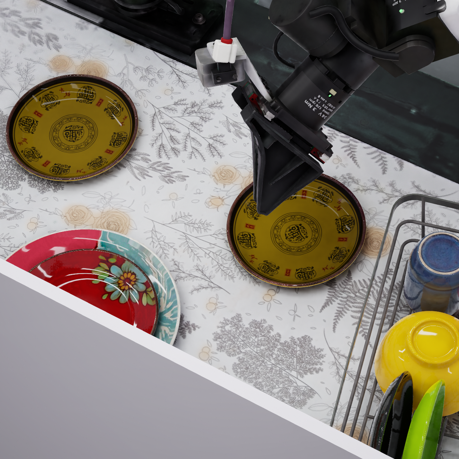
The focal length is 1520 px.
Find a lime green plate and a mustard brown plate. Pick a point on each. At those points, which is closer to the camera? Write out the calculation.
Lime green plate: pixel (423, 444), depth ~ 135.6 cm
Mustard brown plate: pixel (61, 108), depth ~ 176.6 cm
Compare the depths: 135.6 < 176.6
Closer to the camera: lime green plate
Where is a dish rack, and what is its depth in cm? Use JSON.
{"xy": [420, 197], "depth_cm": 154.5}
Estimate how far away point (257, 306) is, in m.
1.62
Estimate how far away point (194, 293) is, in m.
1.63
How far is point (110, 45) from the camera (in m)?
1.82
